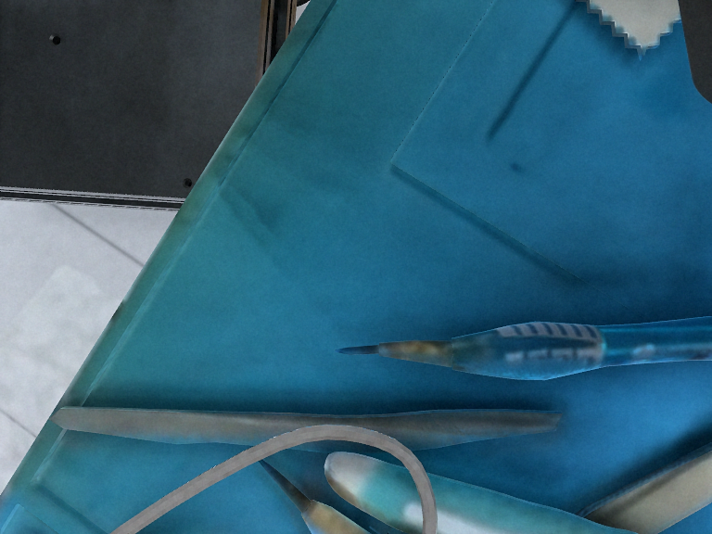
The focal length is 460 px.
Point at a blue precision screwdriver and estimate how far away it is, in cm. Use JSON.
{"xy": [546, 349], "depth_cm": 10.1}
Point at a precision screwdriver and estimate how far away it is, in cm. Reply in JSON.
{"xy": [324, 519], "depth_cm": 11.1}
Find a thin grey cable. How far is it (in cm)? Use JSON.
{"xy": [190, 488], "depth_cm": 9.3}
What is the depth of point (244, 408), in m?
0.121
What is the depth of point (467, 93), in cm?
11.9
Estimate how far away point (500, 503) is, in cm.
10.0
